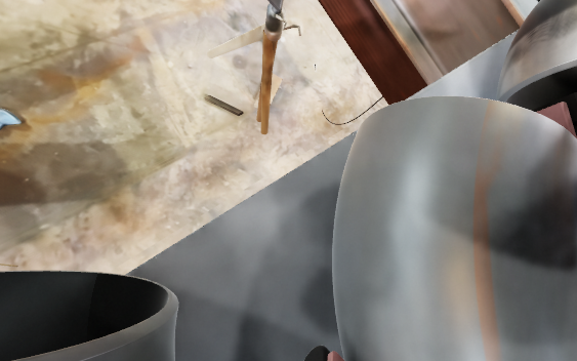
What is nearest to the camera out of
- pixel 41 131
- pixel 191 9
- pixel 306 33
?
pixel 41 131

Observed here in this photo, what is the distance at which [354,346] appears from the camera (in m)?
0.10

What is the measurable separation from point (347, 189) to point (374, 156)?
0.072 feet

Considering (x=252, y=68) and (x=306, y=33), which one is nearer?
(x=252, y=68)

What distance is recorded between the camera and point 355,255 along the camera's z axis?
4.01 inches

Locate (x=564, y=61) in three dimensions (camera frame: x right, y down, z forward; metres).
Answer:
(0.200, -0.086, 0.160)

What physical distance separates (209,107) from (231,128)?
18.2 cm

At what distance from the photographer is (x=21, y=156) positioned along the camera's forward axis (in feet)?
3.94

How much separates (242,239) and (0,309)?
120 mm

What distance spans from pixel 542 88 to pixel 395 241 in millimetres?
309

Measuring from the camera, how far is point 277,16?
0.78 meters

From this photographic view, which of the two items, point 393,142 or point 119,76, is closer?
point 393,142

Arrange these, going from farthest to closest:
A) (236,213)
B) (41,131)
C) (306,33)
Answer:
(306,33)
(41,131)
(236,213)

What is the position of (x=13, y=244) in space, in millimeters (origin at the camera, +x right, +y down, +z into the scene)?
(-1268, 301, 1121)

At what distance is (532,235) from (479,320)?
3.4 centimetres

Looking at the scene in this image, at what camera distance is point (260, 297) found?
0.16m

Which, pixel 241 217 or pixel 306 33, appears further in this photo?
pixel 306 33

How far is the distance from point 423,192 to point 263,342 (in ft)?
0.46

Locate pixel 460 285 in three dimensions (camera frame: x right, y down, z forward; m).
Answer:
(0.058, 0.036, 0.073)

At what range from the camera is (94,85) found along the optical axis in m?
1.34

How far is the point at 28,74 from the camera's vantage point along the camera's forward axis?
1287 mm

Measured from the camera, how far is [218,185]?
1.35 metres

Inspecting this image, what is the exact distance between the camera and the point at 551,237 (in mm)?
73
